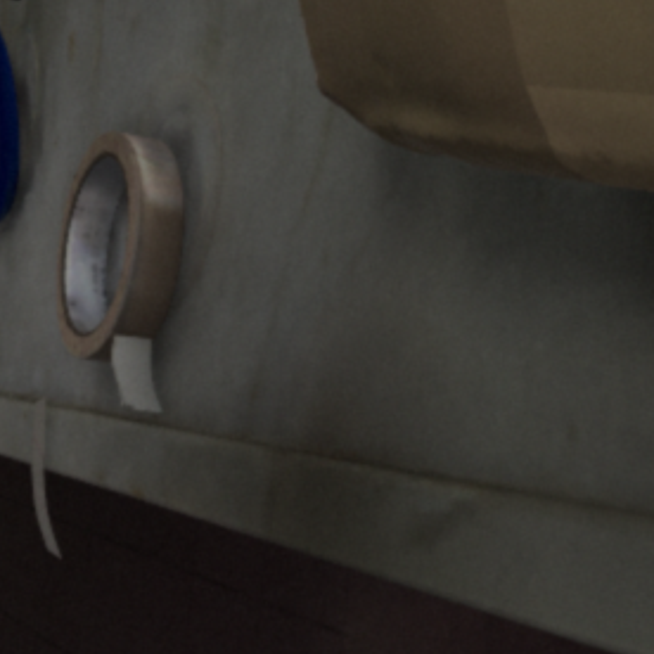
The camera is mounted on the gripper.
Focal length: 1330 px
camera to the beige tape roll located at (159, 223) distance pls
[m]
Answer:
roughly 0.535m
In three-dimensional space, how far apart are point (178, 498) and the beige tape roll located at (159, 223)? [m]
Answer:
roughly 0.110m
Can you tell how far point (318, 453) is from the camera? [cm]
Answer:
roughly 41.9cm
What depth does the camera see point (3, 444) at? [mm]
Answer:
roughly 706mm
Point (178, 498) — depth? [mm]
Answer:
roughly 505mm
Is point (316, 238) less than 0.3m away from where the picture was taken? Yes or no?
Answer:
no
